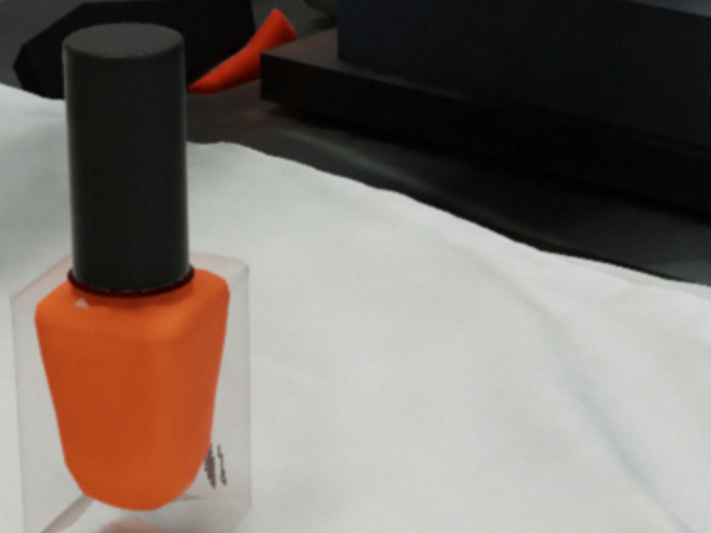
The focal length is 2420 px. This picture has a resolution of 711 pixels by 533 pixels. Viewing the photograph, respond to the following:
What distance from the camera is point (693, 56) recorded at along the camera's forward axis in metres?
0.607

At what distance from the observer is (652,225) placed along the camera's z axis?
61.6 cm

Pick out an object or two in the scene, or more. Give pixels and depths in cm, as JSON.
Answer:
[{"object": "orange nail polish", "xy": [139, 375], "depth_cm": 33.5}]

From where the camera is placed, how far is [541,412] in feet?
1.306

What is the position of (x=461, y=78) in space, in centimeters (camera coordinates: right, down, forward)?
(2.9, -5.1, 65.6)

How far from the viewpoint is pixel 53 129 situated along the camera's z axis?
1.717 ft

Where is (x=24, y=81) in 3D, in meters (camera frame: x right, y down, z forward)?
(-0.093, -0.052, 0.676)

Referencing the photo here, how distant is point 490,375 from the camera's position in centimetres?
41.4

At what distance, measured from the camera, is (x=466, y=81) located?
65.5 centimetres

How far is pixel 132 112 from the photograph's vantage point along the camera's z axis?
328 millimetres

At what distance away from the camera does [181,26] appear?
27.91 inches
